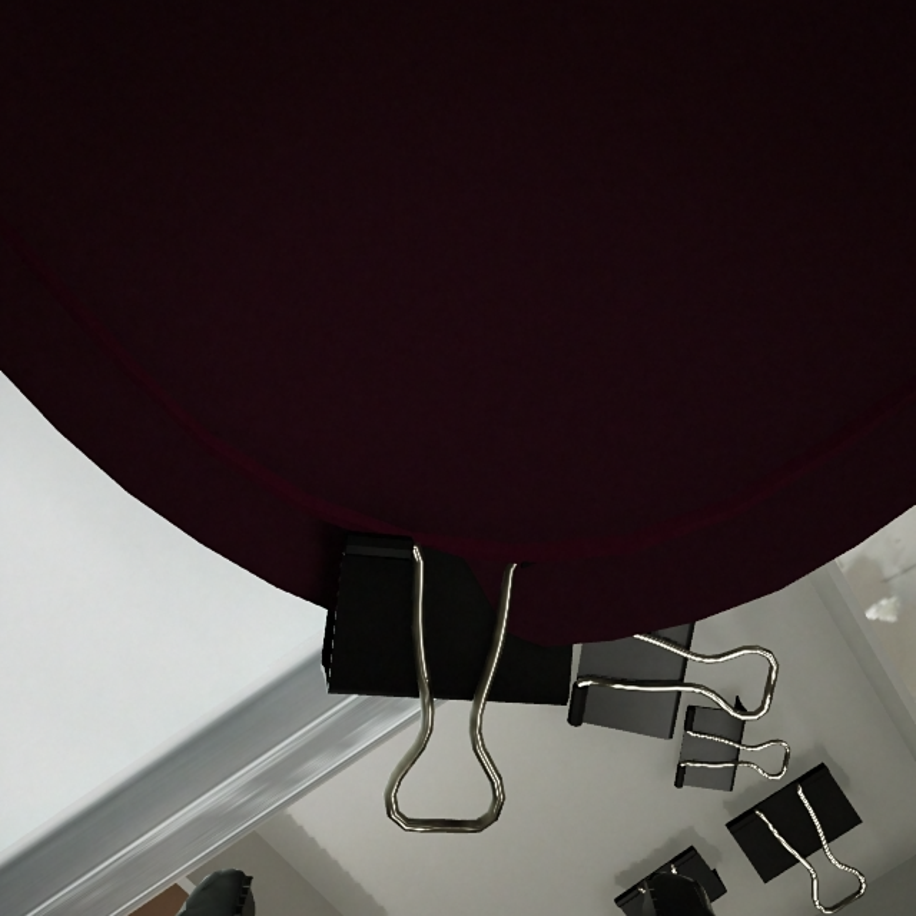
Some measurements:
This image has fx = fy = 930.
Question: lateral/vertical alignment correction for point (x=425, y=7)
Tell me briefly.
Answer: 0.1 cm left and 8.2 cm up, roughly.

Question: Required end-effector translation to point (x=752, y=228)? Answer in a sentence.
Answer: 2.3 cm right, 6.8 cm up and 0.7 cm forward to get there.

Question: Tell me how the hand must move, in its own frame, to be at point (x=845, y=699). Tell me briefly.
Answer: You'd move 8.5 cm right, 5.4 cm down and 9.2 cm forward.

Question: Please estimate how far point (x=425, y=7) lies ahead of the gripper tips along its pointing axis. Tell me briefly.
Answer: Looks like 1.4 cm.

